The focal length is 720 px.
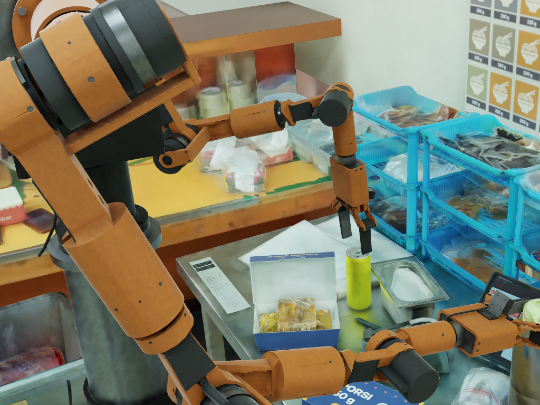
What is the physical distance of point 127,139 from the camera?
2.901 ft

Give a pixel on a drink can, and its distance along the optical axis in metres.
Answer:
(362, 273), 1.509 metres

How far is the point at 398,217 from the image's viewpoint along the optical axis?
1.875m

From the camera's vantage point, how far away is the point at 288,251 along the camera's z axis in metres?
1.747

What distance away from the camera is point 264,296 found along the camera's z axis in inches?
59.42

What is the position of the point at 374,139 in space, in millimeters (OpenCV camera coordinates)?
(332, -201, 2314)

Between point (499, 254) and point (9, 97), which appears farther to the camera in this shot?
point (499, 254)

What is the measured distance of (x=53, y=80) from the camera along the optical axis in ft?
1.868

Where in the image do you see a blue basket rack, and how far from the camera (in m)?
(383, 99), 1.886 m

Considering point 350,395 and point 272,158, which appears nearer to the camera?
point 350,395

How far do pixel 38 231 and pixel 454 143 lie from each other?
1.142 meters

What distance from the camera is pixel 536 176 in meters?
1.351

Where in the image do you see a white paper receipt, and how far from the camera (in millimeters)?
(215, 276), 1724 millimeters

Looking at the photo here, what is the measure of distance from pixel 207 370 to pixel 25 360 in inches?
73.78

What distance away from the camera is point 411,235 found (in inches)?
68.08

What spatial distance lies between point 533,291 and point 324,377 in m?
0.641

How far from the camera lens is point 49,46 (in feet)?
1.868

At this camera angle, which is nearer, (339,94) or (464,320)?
(464,320)

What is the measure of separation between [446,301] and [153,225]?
0.746m

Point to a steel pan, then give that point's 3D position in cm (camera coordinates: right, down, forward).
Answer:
(395, 305), at (25.1, 20.6, 145.5)

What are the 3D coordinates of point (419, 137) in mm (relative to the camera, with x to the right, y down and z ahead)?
(341, -149, 1654)
